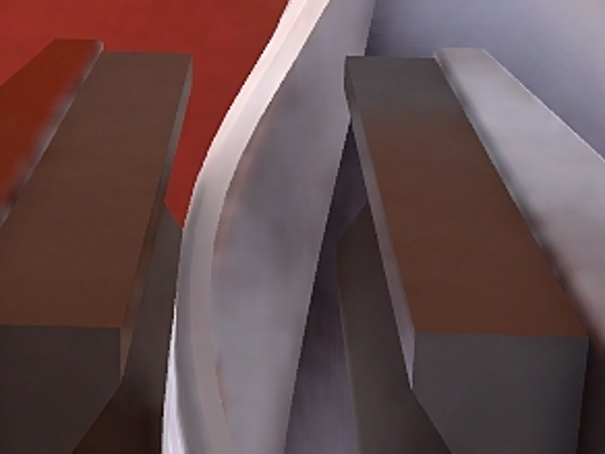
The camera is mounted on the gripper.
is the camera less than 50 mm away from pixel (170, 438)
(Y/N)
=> N
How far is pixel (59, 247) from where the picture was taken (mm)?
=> ~71 mm
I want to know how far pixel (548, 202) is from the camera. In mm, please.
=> ~78 mm
